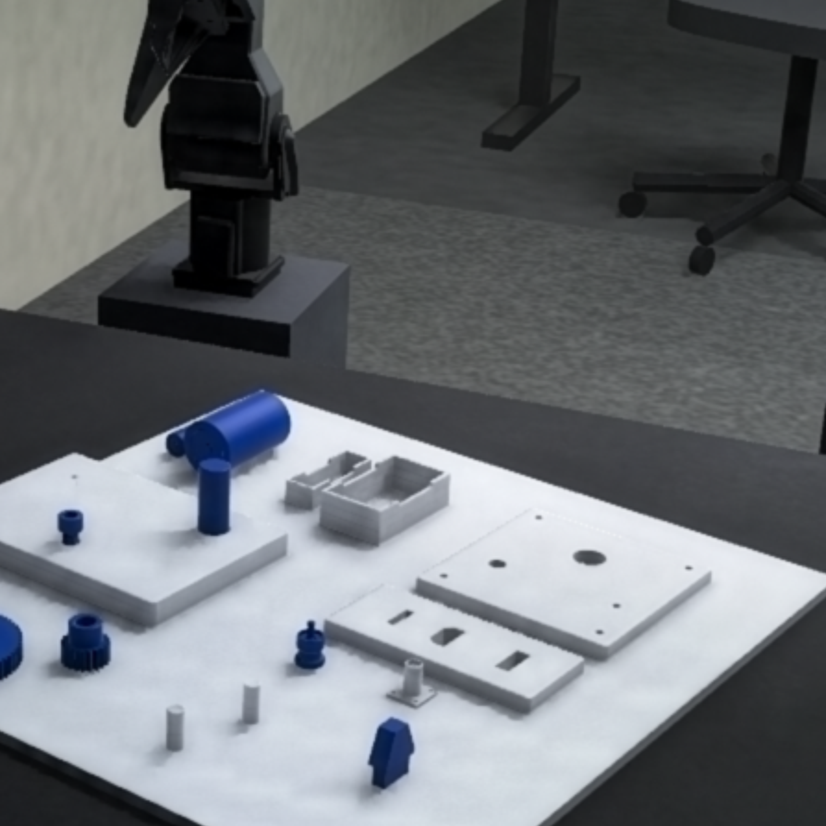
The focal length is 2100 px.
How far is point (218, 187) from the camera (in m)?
1.45
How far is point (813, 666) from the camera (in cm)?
101.7
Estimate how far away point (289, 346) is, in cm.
142.8
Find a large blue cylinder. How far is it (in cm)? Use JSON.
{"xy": [248, 418], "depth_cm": 116.9}
